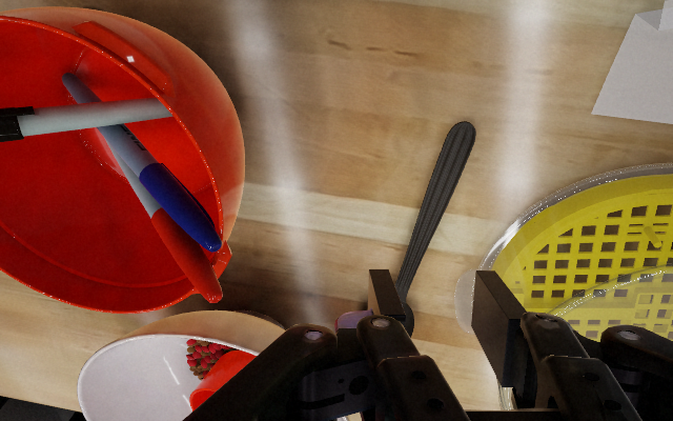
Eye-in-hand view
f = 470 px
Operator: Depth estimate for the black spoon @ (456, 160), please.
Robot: 242 mm, roughly.
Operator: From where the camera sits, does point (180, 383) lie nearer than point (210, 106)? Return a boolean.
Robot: False
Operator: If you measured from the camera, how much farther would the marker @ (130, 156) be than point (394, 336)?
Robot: Close to 93 mm.
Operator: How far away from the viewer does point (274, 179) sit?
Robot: I'd estimate 268 mm.
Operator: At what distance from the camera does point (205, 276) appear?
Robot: It's 187 mm away.
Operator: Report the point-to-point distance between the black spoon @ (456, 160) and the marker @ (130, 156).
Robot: Best guess: 157 mm.
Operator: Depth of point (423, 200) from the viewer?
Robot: Approximately 256 mm.
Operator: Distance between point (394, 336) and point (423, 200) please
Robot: I'd say 149 mm.
